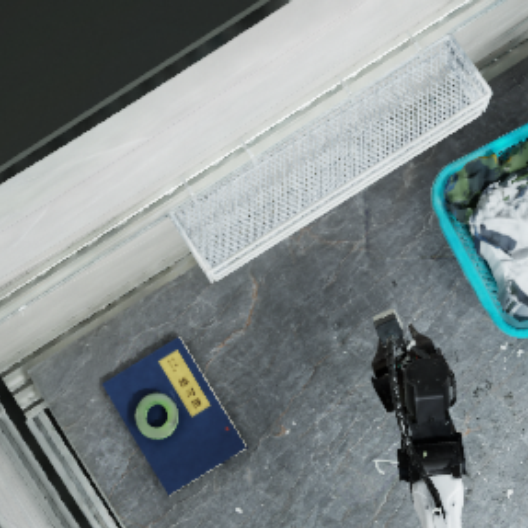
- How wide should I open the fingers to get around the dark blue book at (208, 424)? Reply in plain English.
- The dark blue book at (208, 424) is roughly 0.13m across.
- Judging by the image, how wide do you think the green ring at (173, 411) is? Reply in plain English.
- The real width of the green ring at (173, 411) is roughly 0.06m.
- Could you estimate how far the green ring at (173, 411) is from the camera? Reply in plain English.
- The green ring at (173, 411) sits 4.13m from the camera.
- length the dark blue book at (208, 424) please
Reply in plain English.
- The estimate for the length of the dark blue book at (208, 424) is 0.19m.
